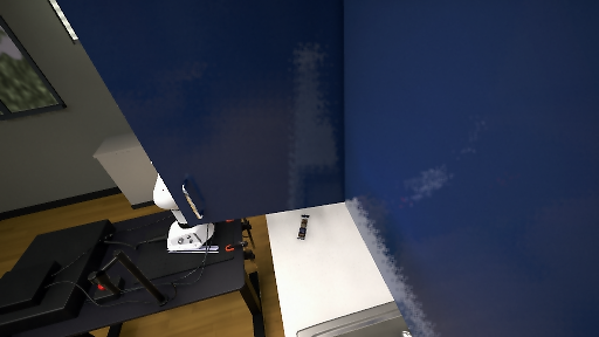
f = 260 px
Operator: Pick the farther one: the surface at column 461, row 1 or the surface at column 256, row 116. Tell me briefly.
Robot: The surface at column 256, row 116 lies farther out.
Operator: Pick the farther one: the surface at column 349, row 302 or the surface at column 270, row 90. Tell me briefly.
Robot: The surface at column 349, row 302 lies farther out.
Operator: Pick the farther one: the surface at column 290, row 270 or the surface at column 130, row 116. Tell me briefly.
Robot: The surface at column 290, row 270 lies farther out.
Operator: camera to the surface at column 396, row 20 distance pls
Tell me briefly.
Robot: Depth: 27.3 centimeters.
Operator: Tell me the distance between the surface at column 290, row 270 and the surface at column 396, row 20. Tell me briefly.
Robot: 109.2 centimeters or so.
